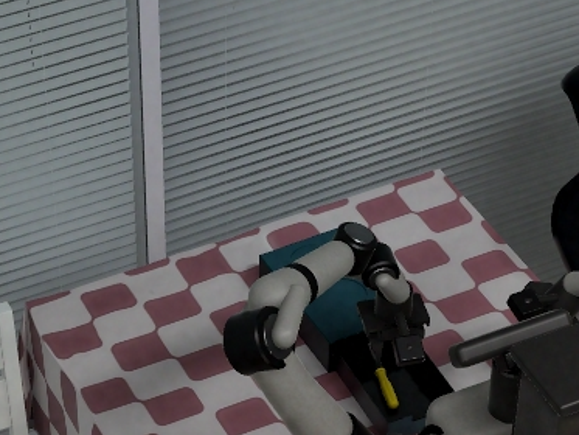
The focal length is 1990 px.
Input: Relative to pixel <495, 395>, how far back does the yellow handled screwdriver at pixel <390, 393> sit? Answer in a sentence.
Output: Along the optical axis, the yellow handled screwdriver at pixel <390, 393> lies beyond pixel <495, 395> by 1.4 ft.
Input: Which object lies further away from the lens, pixel <537, 350> or pixel <69, 300>? Answer in a sentence.
Output: Of the pair pixel <537, 350> and pixel <69, 300>, the one farther out is pixel <69, 300>.
Input: What is the depth value of pixel <247, 426>? Answer in a sentence.
Output: The distance between the camera and pixel <247, 426> comes out to 10.3 ft.
Input: Compute the depth of pixel <466, 238> in camera coordinates. Answer in a sentence.
Output: Seen from the camera, pixel <466, 238> lies at a depth of 11.4 ft.
Input: Distance of pixel <114, 396> from the lens? Tell me briefly.
Output: The distance from the camera to pixel <114, 396> is 10.4 ft.
Input: Estimate, in the real 3D scene, the distance from pixel <69, 300> to pixel <247, 426>. Tell me briefly.
Output: The estimated distance from pixel <247, 426> to pixel <69, 300> is 1.4 ft.
Input: So is pixel <492, 243> further from the camera than 20 ft, would you say? True or false?
Output: False.
